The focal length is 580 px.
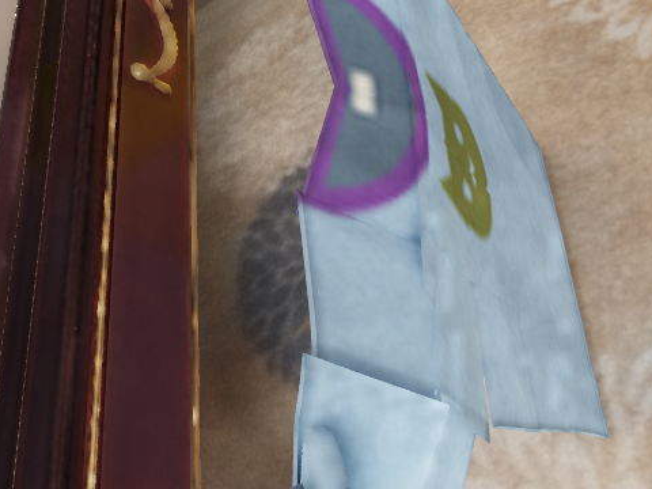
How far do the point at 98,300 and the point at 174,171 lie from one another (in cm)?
16.0

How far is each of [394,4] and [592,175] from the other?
15.28 inches

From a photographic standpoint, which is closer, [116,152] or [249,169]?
[116,152]

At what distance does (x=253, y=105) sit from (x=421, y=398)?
2.872 feet

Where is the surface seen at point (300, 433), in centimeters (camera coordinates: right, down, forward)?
(-0.9, 7.0, 21.5)

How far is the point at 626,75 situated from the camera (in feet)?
2.184

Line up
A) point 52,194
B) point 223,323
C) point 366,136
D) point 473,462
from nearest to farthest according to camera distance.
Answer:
1. point 366,136
2. point 52,194
3. point 473,462
4. point 223,323

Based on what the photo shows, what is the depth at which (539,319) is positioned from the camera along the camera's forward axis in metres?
0.461

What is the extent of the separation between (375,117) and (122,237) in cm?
23.9

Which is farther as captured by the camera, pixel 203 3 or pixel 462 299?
pixel 203 3

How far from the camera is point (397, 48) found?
355 millimetres

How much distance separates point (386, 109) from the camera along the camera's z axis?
332 mm

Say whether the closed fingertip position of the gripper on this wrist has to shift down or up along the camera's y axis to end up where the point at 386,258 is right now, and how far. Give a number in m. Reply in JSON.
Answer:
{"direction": "up", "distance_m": 0.085}

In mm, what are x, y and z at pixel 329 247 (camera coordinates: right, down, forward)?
(1, 2, 267)

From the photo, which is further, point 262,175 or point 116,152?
point 262,175

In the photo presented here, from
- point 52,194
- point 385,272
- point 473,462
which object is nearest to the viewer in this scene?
point 385,272

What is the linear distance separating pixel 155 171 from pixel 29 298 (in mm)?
187

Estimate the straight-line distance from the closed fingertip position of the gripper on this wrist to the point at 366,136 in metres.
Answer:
0.180

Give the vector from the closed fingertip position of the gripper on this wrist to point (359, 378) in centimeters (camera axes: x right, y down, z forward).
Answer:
(1.5, -4.1, 0.3)

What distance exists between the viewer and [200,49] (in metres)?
1.180

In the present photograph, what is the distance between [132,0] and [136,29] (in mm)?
33

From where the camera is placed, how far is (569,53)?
2.337 feet

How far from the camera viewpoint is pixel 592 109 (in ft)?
2.220

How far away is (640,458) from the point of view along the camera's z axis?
1.825 ft

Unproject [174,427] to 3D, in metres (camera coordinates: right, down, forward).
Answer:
(-0.116, 0.140, 0.444)

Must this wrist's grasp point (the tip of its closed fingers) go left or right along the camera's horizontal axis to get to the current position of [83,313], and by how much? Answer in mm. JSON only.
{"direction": "left", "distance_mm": 171}

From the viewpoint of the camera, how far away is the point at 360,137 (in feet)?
1.031
